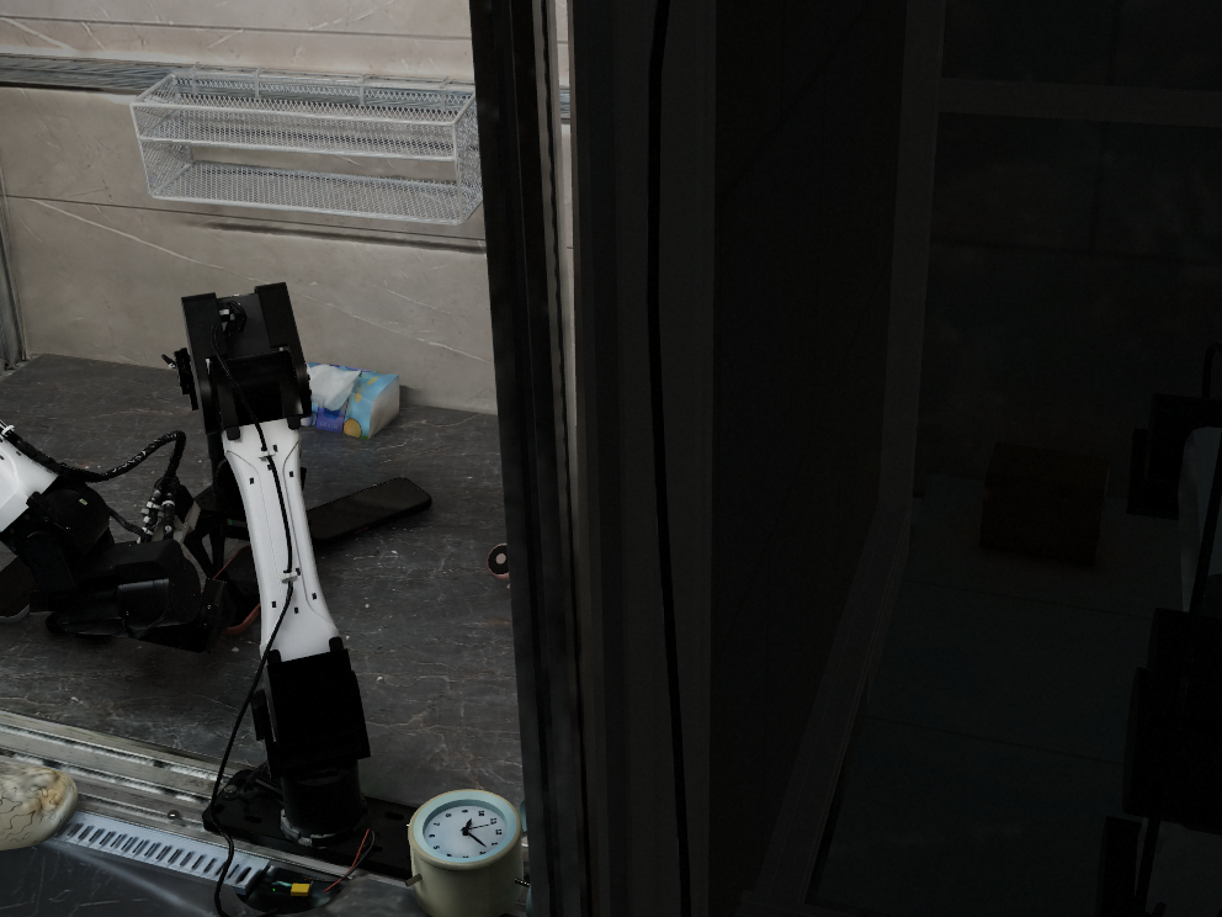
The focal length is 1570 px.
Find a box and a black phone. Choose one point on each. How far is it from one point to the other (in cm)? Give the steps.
Box: at (1046, 523), depth ≈ 163.1 cm
Black phone: at (365, 507), depth ≈ 178.9 cm
Offset in the image plane ≈ 72.5 cm
Depth offset = 178.9 − 163.1 = 15.8 cm
Distance = √(offset in the image plane² + depth offset²) = √(72.5² + 15.8²) = 74.2 cm
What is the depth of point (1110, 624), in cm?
153.9
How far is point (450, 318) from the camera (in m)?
2.023
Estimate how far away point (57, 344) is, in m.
2.275
